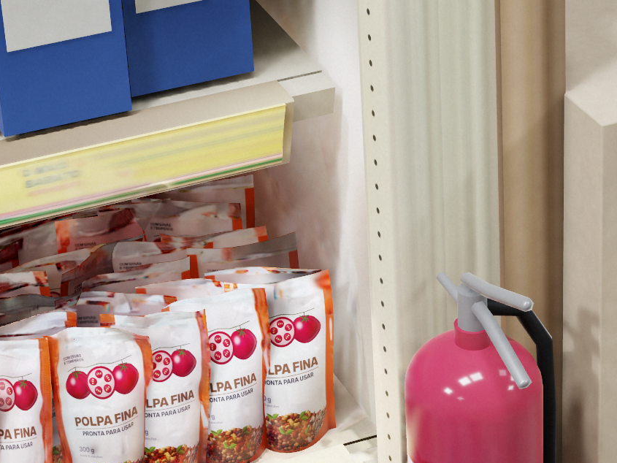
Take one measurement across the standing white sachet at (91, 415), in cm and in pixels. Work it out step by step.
Actual span ~ 8.6 cm
Endpoints: (57, 421), (145, 407)
Span in pixels = sqrt((145 - 57)**2 + (421 - 407)**2) = 89 px
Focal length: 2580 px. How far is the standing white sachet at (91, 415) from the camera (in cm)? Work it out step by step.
Distance = focal length * actual span / span in pixels = 2580 * 8.6 / 89 = 249.3 cm
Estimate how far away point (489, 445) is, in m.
2.216
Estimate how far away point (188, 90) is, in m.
2.422
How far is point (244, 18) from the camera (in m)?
2.400
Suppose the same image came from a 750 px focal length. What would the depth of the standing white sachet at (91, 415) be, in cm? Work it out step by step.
Distance = focal length * actual span / span in pixels = 750 * 8.6 / 89 = 72.5 cm
